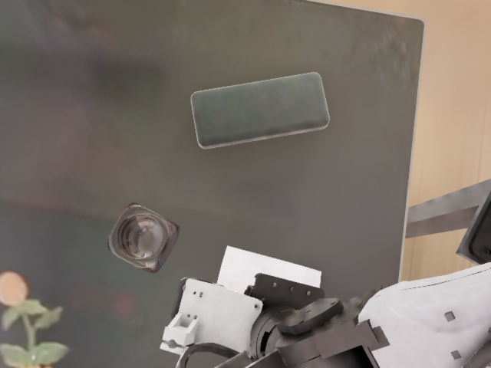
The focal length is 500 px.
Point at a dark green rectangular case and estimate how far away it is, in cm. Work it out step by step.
Pixel: (236, 117)
Opposite edges: (194, 121), (326, 99)
Span in pixels = √((326 − 194)² + (121 − 99)²) = 134 px
Actual span ≈ 15.4 cm
Distance = focal length × actual span / span in pixels = 500 × 15.4 / 134 = 57.5 cm
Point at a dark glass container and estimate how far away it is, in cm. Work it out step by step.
Pixel: (136, 247)
Opposite edges: (115, 223), (170, 252)
Span in pixels = √((170 − 115)² + (252 − 223)²) = 62 px
Actual span ≈ 6.8 cm
Distance = focal length × actual span / span in pixels = 500 × 6.8 / 62 = 54.8 cm
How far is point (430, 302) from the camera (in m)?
0.239
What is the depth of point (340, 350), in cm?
25.9
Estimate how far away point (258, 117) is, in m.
0.575
